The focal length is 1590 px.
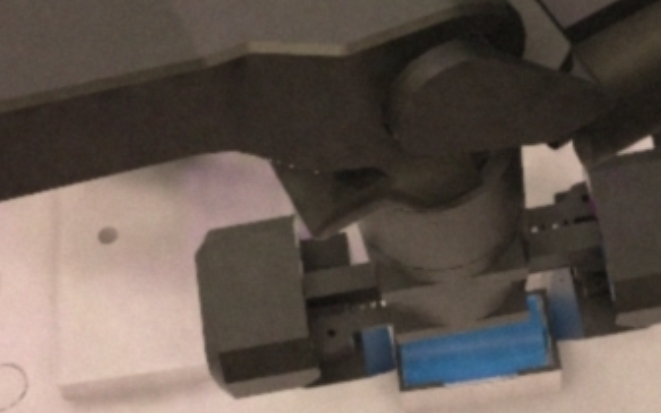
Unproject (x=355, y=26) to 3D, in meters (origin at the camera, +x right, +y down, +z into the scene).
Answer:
(0.006, -0.045, 0.397)

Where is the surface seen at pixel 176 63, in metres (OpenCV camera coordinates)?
(-0.038, -0.035, 0.388)

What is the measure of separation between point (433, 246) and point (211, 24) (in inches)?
4.96

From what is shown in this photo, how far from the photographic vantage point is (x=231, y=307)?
1.883ft

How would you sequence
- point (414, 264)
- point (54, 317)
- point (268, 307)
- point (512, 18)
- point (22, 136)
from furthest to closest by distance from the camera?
1. point (54, 317)
2. point (268, 307)
3. point (414, 264)
4. point (512, 18)
5. point (22, 136)

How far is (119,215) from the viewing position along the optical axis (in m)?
0.719

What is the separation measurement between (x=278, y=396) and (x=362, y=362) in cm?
8.9

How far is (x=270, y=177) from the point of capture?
72.1 centimetres

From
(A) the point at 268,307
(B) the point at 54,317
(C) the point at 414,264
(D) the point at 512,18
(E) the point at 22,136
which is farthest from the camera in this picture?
(B) the point at 54,317

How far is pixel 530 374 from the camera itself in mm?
639

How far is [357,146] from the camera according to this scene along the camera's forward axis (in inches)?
16.65

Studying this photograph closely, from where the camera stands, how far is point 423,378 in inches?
25.28

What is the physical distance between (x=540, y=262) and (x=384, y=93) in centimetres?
18.3

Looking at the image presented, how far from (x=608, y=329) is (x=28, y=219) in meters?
0.293

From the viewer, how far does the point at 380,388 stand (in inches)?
26.23

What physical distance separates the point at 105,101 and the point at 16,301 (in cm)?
34.9

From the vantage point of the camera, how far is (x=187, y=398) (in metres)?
0.675

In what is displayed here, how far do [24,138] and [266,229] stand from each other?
0.213 meters

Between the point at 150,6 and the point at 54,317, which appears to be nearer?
the point at 150,6

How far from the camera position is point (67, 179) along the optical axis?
0.399m

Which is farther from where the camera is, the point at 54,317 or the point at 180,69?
the point at 54,317

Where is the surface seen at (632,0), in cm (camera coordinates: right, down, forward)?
(8.9, -6.1, 46.7)

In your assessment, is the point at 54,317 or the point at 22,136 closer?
the point at 22,136
